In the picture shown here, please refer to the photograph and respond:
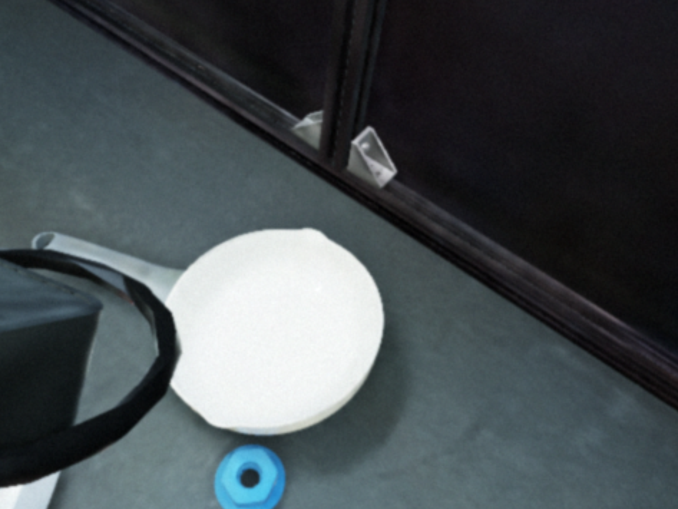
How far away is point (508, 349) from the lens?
35.3cm

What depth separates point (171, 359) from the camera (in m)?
0.124

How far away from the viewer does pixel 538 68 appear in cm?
27.6

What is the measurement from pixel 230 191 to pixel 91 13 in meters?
0.197

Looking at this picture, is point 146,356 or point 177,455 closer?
point 177,455

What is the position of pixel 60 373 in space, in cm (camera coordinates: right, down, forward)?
(-5.1, 2.2, 11.0)

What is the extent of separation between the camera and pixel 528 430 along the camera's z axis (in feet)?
1.073

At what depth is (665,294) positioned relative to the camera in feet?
1.054

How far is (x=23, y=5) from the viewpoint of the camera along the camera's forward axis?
0.477 metres

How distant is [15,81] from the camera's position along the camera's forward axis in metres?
0.431

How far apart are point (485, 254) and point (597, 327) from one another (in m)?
0.078

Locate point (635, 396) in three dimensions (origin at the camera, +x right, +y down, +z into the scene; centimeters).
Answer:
(17.5, 8.4, 34.4)

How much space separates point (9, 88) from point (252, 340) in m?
0.271

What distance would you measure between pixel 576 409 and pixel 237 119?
0.296 metres

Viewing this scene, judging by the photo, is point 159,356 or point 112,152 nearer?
point 159,356

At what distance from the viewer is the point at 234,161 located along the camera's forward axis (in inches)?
16.15

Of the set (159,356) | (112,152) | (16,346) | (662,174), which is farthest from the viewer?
(112,152)
